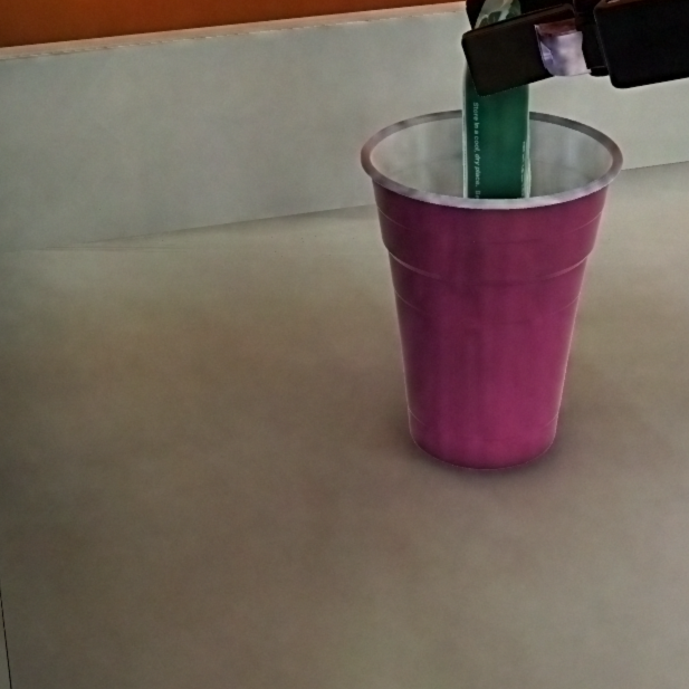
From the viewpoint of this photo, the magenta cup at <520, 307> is 0.503 meters away.
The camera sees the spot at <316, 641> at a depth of 0.460 meters.
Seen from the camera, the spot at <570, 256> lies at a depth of 0.498 meters.
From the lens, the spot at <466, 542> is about 0.505 meters away.
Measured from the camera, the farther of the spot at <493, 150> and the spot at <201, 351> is the spot at <201, 351>.
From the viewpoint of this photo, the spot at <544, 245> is 0.488 meters away.
